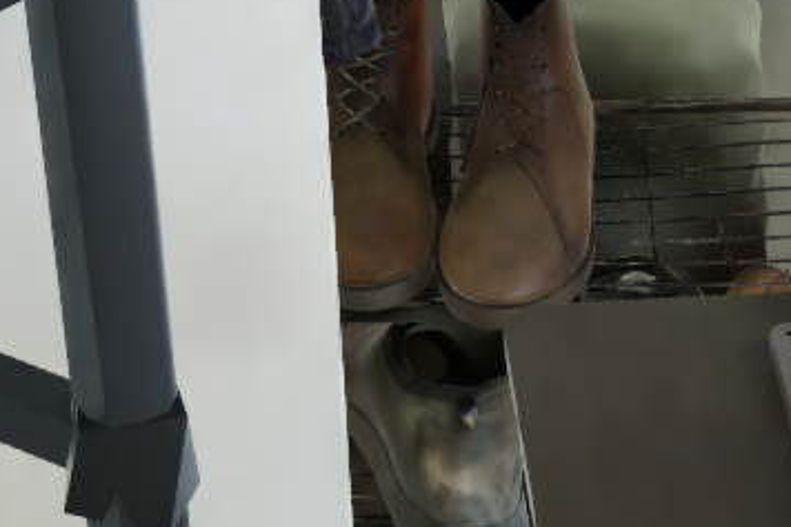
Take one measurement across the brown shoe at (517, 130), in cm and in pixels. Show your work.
Actual size ≈ 9.5 cm
Endpoints: (471, 124), (595, 141)
Size in pixels = √((595 − 471)² + (141 − 124)²) = 125 px
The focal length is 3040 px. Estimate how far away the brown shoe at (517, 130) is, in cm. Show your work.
Depth = focal length × actual size ÷ size in pixels = 3040 × 9.5 ÷ 125 = 231.0 cm
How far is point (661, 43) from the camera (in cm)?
247.2
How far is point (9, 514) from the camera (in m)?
2.022
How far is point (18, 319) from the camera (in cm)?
193.3
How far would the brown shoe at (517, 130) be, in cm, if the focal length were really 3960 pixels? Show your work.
Depth = focal length × actual size ÷ size in pixels = 3960 × 9.5 ÷ 125 = 301.0 cm
